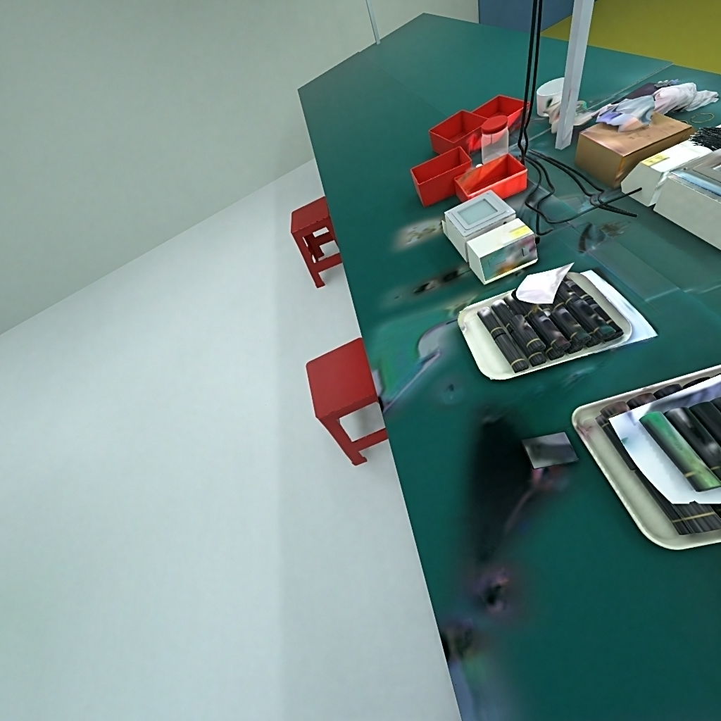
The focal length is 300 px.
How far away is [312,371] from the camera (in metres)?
1.298

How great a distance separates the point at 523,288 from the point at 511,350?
142mm

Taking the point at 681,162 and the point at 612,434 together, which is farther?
the point at 681,162

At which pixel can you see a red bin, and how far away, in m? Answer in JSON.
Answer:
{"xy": [435, 186], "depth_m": 1.012}

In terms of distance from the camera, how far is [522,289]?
2.138 ft

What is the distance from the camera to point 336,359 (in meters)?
1.279

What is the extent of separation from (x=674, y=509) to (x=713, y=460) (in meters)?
0.083

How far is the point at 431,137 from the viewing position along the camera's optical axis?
120.2 centimetres

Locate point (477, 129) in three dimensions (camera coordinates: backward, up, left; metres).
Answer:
(-1.074, 0.829, -0.422)

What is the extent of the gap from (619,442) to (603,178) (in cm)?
77.4

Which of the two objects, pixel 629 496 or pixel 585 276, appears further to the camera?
pixel 585 276

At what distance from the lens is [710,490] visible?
0.389 meters

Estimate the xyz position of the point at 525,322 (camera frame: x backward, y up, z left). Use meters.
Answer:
(-0.634, 0.081, -0.350)

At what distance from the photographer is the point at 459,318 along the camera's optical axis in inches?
29.24

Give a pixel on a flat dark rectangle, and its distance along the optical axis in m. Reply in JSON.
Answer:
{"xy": [548, 457], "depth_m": 0.524}

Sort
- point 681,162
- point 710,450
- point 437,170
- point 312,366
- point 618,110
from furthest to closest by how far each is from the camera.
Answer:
point 312,366 → point 437,170 → point 618,110 → point 681,162 → point 710,450

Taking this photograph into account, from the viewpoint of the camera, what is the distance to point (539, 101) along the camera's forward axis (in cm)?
106.9

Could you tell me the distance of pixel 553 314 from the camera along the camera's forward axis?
63.0cm
